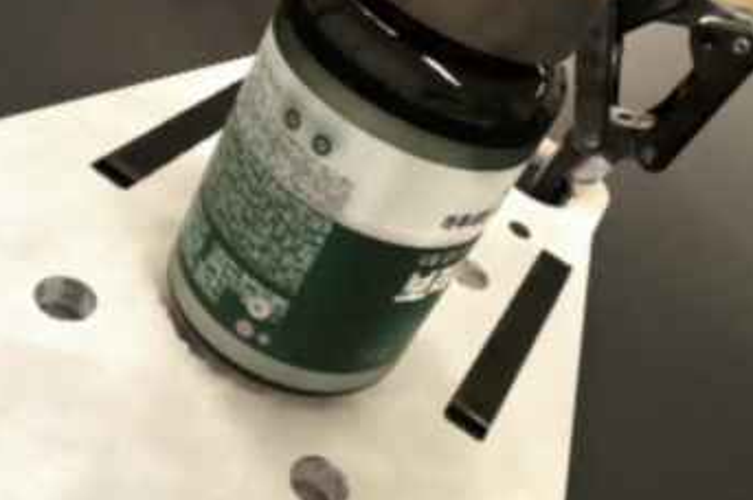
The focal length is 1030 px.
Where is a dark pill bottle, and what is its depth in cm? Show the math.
Location: (301, 290)
Edges: (226, 122), (467, 255)
Apparent size = √((467 − 226)² + (255 − 122)²) = 275 px
True size ≈ 5.9 cm
Distance from the camera = focal length × true size ÷ apparent size = 1030 × 5.9 ÷ 275 = 22.1 cm
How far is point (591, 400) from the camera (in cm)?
32.2
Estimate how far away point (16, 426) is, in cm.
20.1
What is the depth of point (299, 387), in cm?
23.3
